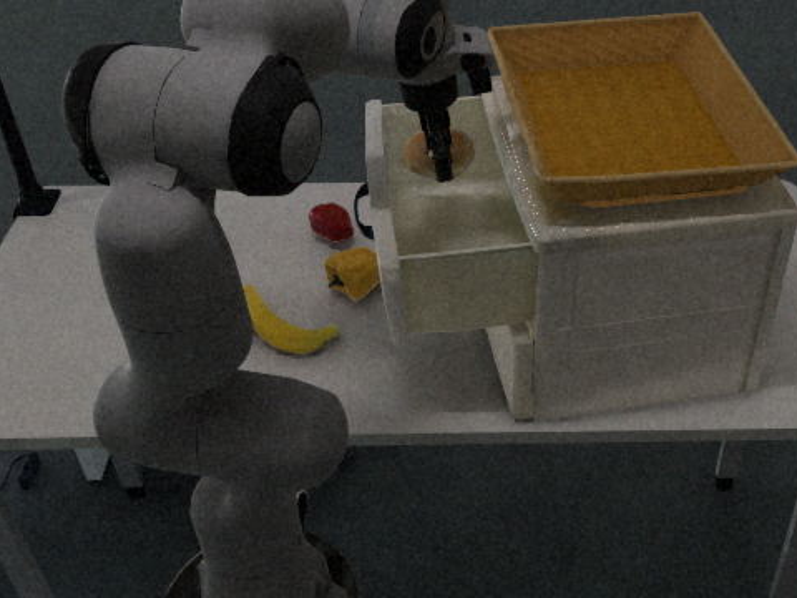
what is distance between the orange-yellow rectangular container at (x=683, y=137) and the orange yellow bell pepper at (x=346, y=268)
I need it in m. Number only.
0.6
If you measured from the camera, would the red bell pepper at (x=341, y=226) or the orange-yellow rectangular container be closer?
orange-yellow rectangular container
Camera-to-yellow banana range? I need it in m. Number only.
1.6
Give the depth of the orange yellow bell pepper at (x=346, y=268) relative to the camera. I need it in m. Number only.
1.7
